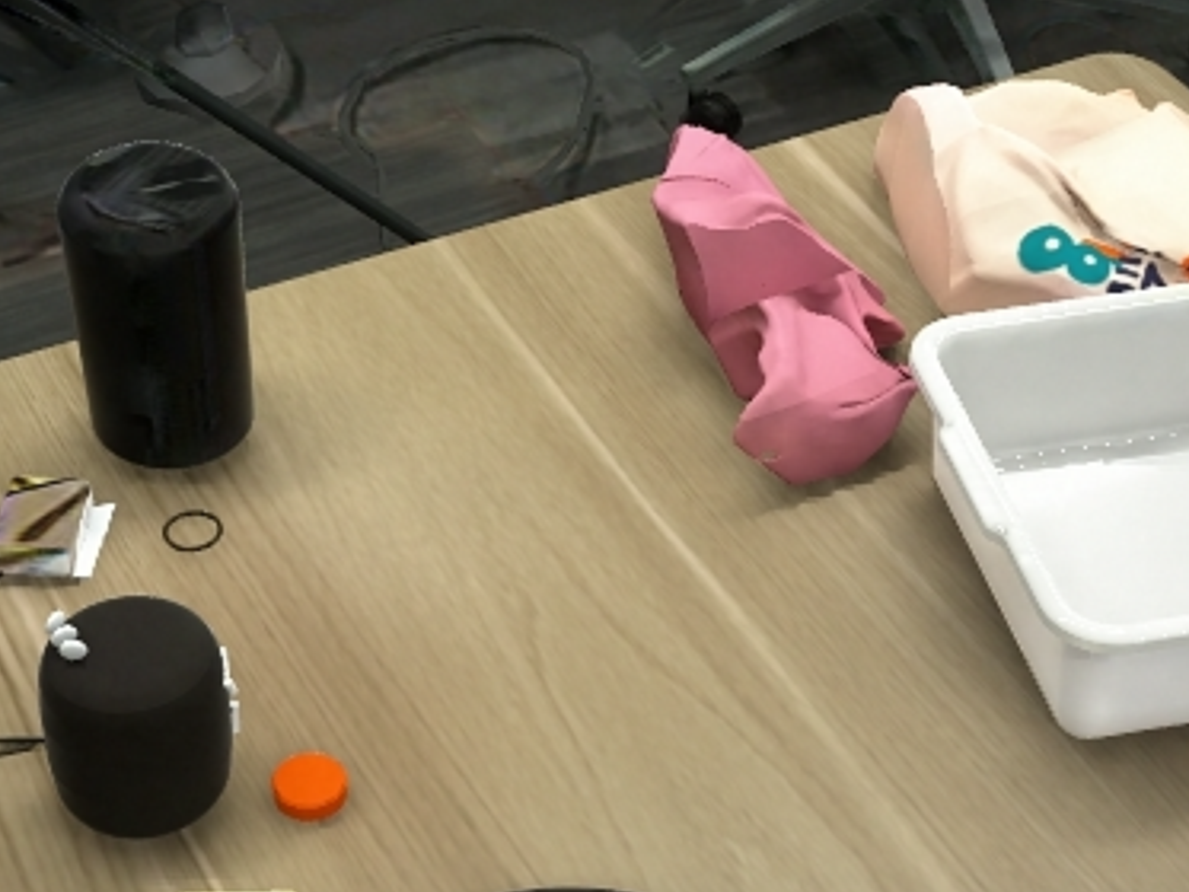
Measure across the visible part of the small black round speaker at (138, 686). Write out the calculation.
Actual size ~ 12.0 cm
Edge pixels: (138, 596), (138, 840)
Size in pixels = 840 - 596 = 244 px
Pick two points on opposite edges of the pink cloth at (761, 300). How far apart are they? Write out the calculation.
Actual size ~ 10.2 cm
Edge pixels: (695, 325), (854, 266)
Size in pixels = sqrt((854 - 695)**2 + (325 - 266)**2) = 170 px
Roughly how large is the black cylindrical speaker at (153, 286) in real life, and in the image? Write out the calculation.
Actual size ~ 18.8 cm
Edge pixels: (143, 143), (168, 470)
Size in pixels = sqrt((168 - 143)**2 + (470 - 143)**2) = 328 px
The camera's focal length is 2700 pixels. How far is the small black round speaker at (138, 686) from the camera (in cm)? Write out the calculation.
Distance = focal length * actual size / size in pixels = 2700 * 12.0 / 244 = 132.8 cm
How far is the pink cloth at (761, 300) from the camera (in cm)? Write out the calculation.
Distance = focal length * actual size / size in pixels = 2700 * 10.2 / 170 = 162.0 cm
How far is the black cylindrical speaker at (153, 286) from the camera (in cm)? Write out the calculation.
Distance = focal length * actual size / size in pixels = 2700 * 18.8 / 328 = 154.8 cm
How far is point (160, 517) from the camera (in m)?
1.532
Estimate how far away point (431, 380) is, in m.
1.625
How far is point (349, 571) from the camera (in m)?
1.496
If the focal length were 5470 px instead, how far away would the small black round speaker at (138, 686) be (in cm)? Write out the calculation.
Distance = focal length * actual size / size in pixels = 5470 * 12.0 / 244 = 269.0 cm
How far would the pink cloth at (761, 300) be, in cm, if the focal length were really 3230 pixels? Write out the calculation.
Distance = focal length * actual size / size in pixels = 3230 * 10.2 / 170 = 193.8 cm
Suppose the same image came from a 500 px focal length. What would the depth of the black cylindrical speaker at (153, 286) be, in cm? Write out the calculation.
Distance = focal length * actual size / size in pixels = 500 * 18.8 / 328 = 28.7 cm
